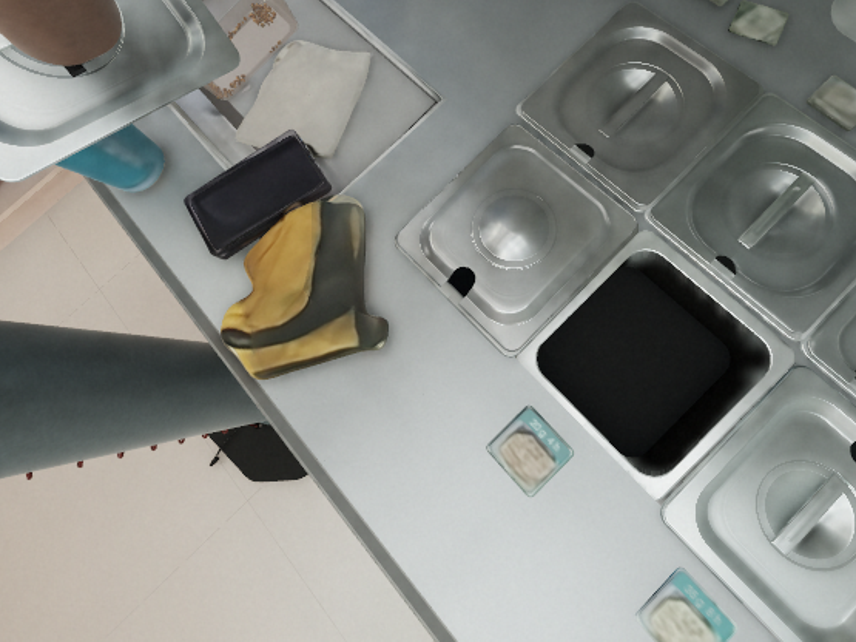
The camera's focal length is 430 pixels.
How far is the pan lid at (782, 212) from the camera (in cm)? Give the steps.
Actual size: about 15.3 cm
Edges: (735, 270), (841, 140)
Size in the image = sqrt((841 - 735)^2 + (270 - 140)^2) = 168 px
Distance from the camera = focal length * actual size / size in the image = 430 * 15.3 / 168 = 39.2 cm
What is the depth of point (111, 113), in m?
0.28
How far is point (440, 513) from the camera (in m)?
0.36
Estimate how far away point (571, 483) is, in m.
0.35
